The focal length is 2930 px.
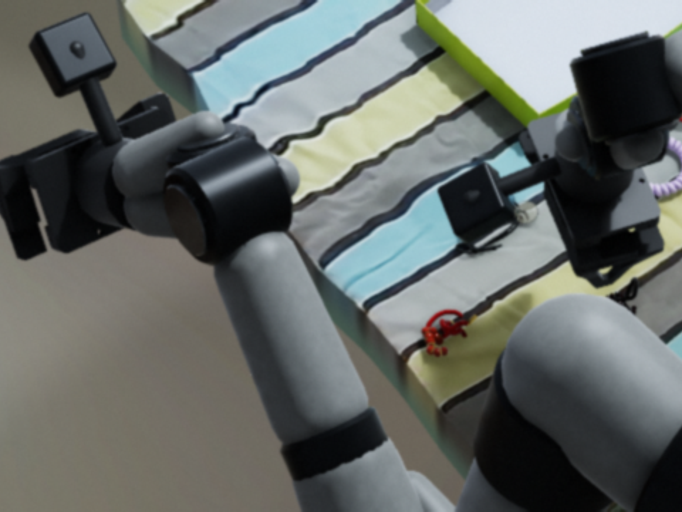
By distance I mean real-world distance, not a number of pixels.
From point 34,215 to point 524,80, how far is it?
1.748ft

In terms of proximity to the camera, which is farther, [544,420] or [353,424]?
[353,424]

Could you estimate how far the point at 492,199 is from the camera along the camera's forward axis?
202.2 centimetres

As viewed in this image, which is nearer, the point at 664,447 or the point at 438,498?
the point at 664,447

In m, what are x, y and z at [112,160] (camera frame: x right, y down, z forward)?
(-0.144, -0.061, 1.860)

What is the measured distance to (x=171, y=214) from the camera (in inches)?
70.04

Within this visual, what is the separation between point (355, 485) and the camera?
1759mm

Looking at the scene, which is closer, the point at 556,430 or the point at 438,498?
the point at 556,430

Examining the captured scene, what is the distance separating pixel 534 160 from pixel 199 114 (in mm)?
359

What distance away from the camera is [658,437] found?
1518mm

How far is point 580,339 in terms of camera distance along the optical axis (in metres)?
1.531

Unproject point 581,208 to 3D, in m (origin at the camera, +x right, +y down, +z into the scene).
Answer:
(0.167, -0.033, 2.037)

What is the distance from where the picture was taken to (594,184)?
2.016m

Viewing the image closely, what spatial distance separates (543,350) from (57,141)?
493 millimetres

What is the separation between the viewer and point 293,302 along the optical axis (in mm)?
1760

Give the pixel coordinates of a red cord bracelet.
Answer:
(428,332)

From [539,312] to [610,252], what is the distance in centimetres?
49.9

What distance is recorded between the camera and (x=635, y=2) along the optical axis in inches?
91.92
